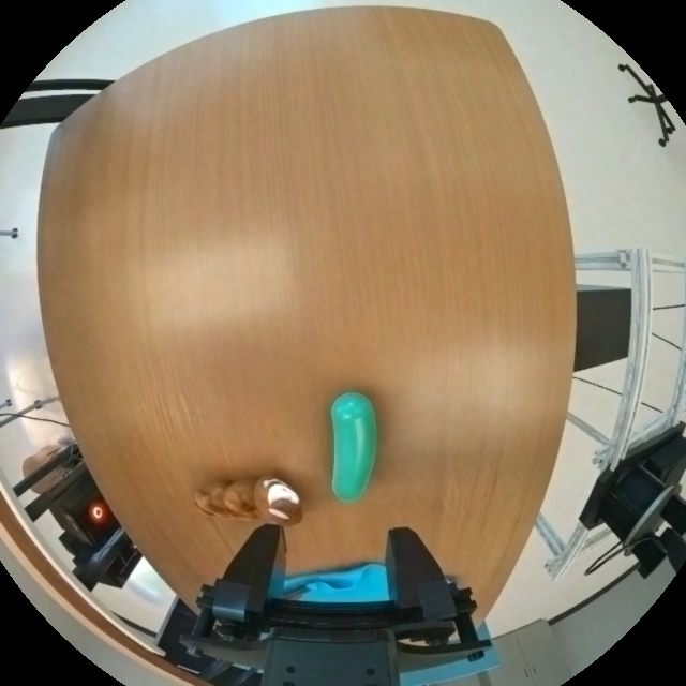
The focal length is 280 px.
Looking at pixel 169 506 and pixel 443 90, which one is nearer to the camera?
pixel 443 90

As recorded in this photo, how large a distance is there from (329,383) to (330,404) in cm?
1.4

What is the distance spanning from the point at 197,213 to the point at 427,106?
0.156 m

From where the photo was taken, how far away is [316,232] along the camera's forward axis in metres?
0.143

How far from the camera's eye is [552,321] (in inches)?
5.92

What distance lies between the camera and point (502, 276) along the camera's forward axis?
5.74 inches

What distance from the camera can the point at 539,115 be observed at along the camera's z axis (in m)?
0.119

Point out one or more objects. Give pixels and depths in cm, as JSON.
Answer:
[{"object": "green toy cucumber", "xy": [356, 447], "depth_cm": 13.9}]

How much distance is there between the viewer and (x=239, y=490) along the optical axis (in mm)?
160

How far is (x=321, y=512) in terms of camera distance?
0.181 m

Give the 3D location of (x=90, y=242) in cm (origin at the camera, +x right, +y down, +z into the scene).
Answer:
(-19.3, -7.6, 14.2)

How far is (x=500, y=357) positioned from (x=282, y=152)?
7.08 inches

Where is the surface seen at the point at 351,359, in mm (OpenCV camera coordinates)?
(5, 9, 157)

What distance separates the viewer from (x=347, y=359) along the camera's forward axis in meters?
0.157

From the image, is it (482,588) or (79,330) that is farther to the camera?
(482,588)

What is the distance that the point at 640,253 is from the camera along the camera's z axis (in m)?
0.149

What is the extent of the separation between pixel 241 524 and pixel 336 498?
8.9cm
